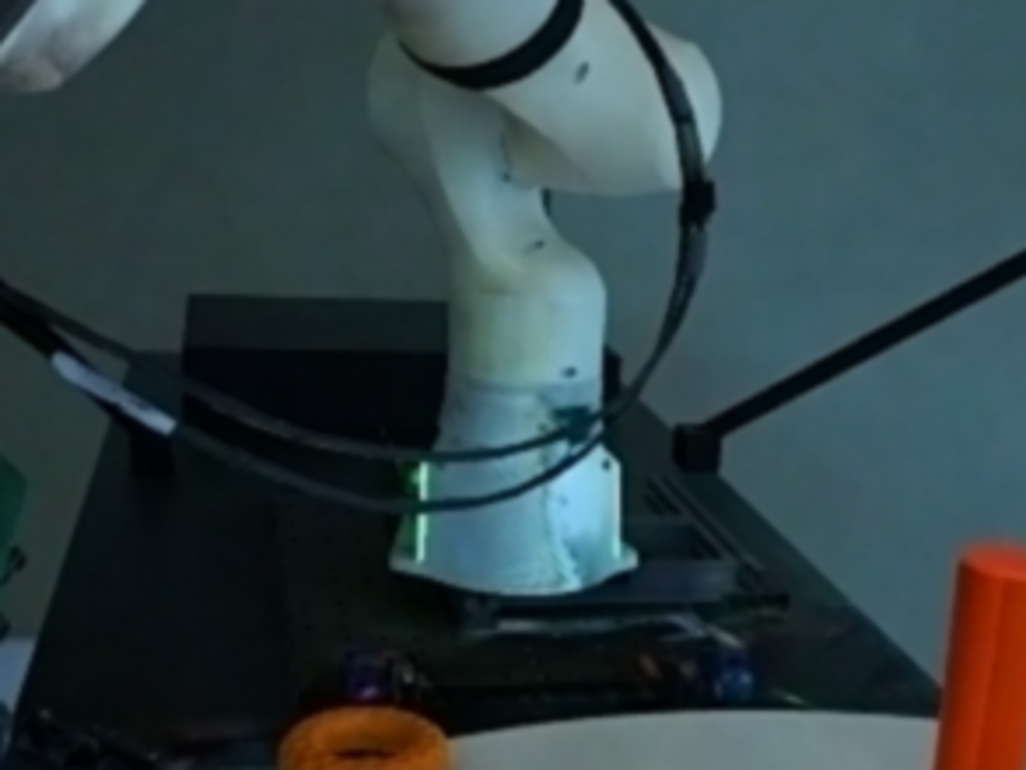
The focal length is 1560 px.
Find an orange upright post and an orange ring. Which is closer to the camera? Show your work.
Orange upright post: pixel (982, 663), depth ≈ 60.2 cm
Orange ring: pixel (302, 743), depth ≈ 80.3 cm
Comparison: 60.2 < 80.3
Closer to the camera: orange upright post
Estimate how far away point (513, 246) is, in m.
1.061
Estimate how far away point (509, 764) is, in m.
0.845
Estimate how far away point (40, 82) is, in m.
0.619
